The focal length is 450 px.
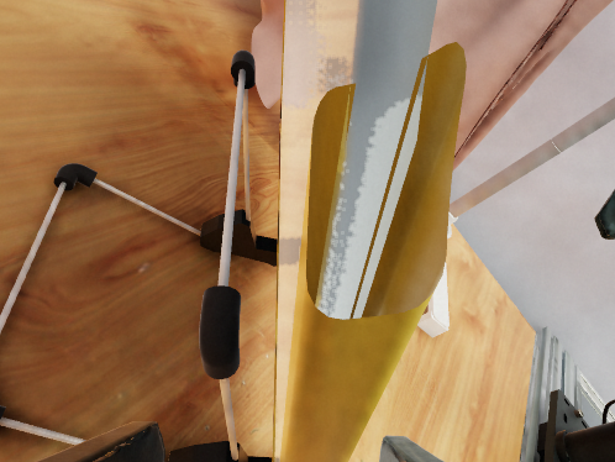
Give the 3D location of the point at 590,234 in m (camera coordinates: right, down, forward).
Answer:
(0.428, 0.005, 0.685)

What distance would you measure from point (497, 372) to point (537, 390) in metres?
0.108

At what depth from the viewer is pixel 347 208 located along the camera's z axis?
3.3 cm

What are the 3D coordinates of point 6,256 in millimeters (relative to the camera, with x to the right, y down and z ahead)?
(-158, 13, 234)

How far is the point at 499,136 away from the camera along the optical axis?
0.710 m

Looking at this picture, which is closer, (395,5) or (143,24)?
(395,5)

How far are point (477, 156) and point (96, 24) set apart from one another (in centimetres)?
57.1

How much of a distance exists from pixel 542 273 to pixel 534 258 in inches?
1.10

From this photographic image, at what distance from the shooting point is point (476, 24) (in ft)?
1.169

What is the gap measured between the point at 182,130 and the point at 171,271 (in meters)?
0.145

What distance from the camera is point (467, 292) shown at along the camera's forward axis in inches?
23.83

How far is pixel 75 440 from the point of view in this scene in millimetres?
201

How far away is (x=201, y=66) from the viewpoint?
1.532 ft

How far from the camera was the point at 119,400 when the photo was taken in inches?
9.08

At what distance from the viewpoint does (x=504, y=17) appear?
0.344m

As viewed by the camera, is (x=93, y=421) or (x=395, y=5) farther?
(x=93, y=421)

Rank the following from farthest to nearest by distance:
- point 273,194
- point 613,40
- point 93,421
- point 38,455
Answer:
point 613,40 → point 273,194 → point 93,421 → point 38,455
